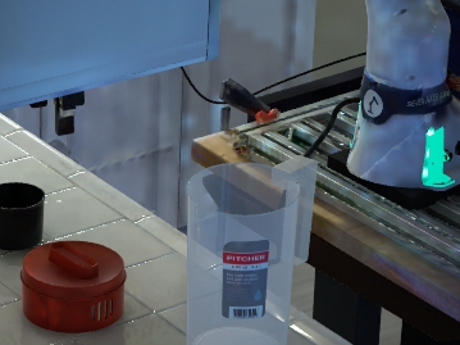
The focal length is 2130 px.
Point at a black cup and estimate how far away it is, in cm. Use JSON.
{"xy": [19, 219], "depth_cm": 261.6}
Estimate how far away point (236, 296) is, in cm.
233.7
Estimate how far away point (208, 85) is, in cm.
439.3
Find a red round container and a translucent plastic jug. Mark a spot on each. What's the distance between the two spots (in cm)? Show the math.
Red round container: pixel (78, 284), depth: about 244.5 cm
Translucent plastic jug: pixel (250, 290), depth: about 233.4 cm
Difference across the image: about 19.3 cm
Depth difference = 244.5 - 233.4 = 11.1 cm
Distance = sqrt(difference across the image^2 + depth difference^2) = sqrt(19.3^2 + 11.1^2) = 22.3 cm
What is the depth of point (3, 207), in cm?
268.2
